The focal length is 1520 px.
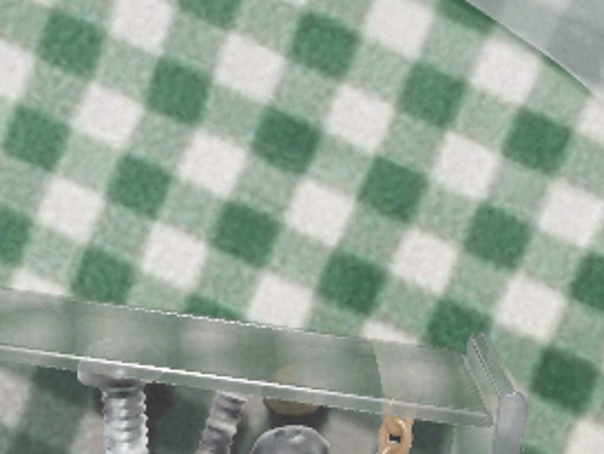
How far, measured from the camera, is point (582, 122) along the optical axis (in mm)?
214

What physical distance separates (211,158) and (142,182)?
10mm

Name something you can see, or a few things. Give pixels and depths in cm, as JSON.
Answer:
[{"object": "silver screw", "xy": [282, 452], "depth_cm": 20.4}]

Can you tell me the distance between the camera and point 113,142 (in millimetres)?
216

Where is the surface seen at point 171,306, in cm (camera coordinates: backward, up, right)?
(-21.8, -1.1, -1.9)

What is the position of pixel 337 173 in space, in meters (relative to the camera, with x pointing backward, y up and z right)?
(-0.216, 0.008, 0.005)

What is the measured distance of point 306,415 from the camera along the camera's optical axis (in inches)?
8.24

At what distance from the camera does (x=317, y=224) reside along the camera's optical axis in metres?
0.216

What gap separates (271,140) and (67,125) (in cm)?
2.9

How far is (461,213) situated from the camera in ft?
0.708

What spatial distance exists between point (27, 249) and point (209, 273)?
2.6 cm

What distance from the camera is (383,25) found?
0.214m

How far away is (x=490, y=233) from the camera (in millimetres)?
216

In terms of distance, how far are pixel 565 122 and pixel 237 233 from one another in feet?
0.160

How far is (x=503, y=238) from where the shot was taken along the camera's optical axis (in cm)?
21.6
